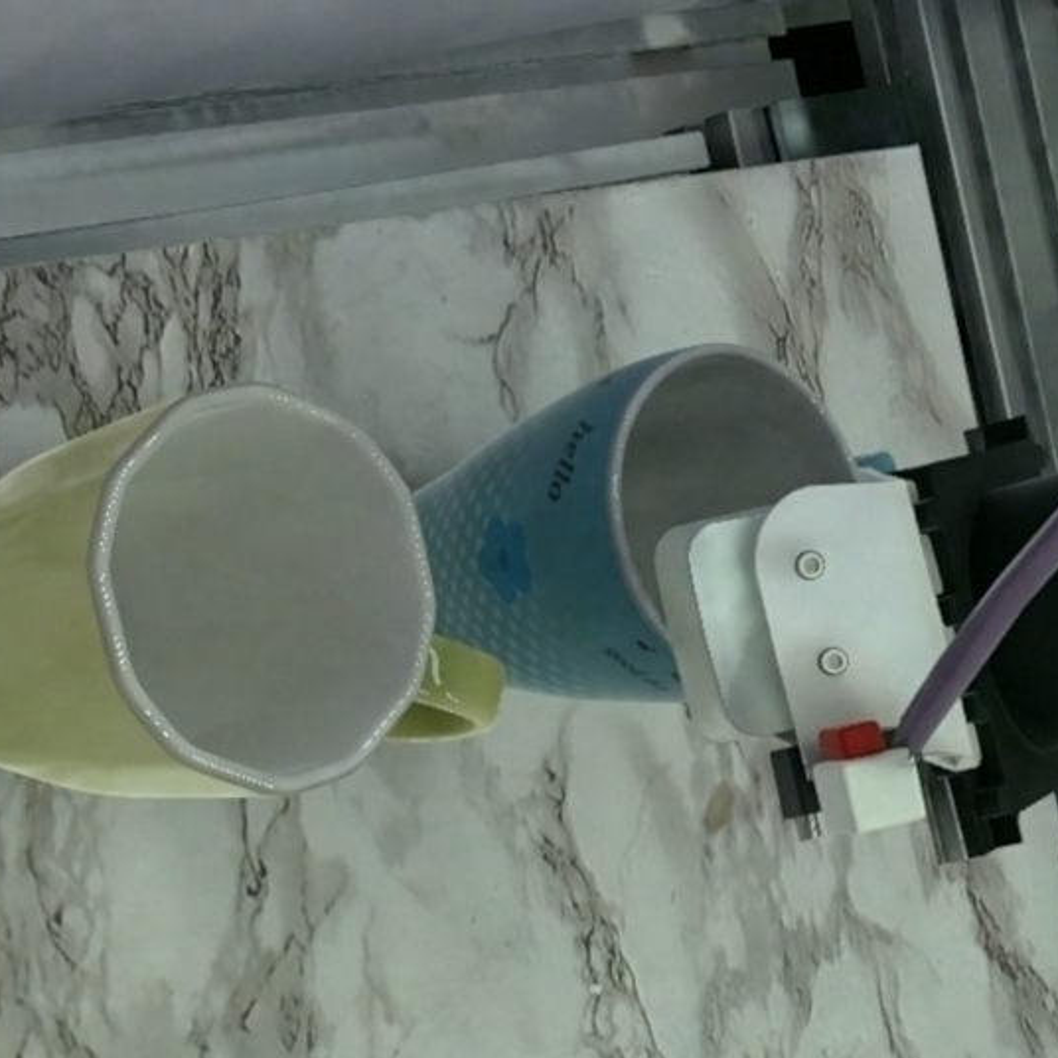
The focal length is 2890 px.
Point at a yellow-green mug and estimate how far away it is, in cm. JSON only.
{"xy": [154, 561], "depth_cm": 66.9}
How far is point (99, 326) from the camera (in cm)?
70.0
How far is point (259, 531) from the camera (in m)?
0.644
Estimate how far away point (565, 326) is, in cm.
80.2
